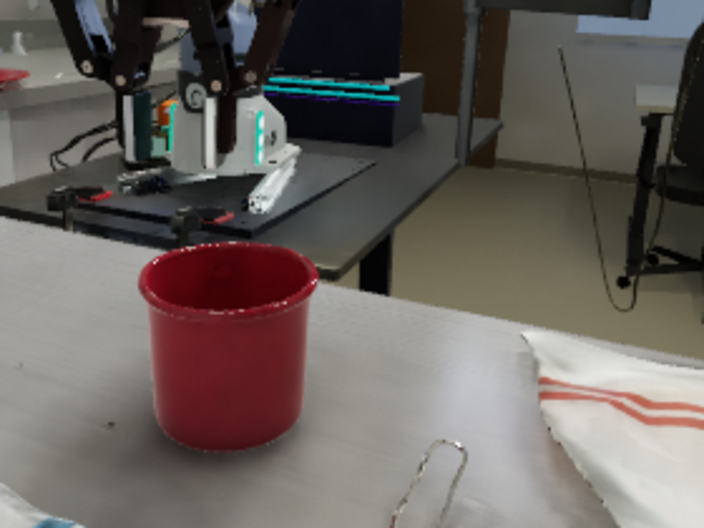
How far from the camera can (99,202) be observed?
957 mm

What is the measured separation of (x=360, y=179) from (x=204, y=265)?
0.77 metres

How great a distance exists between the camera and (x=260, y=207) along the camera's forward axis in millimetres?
919

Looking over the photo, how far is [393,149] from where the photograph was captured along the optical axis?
4.472 feet

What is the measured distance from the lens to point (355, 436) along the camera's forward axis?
0.37 metres

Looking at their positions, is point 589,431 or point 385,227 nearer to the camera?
point 589,431

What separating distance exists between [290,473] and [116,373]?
0.449ft

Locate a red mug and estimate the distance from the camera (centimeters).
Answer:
(247, 300), 40.7 centimeters

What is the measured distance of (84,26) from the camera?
0.34 m

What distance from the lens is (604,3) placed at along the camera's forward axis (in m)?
0.85

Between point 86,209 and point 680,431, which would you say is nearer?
point 680,431

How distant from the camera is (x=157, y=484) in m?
0.33

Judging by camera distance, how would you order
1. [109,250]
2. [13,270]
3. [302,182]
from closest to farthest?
1. [13,270]
2. [109,250]
3. [302,182]

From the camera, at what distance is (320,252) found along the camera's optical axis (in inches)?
32.87

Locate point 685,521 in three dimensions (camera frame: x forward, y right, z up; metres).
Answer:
(0.304, 0.137, -0.104)

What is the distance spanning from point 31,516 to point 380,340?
0.855 feet

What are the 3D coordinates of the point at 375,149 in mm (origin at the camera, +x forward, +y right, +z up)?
(1359, 44, 231)

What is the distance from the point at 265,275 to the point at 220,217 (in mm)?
500
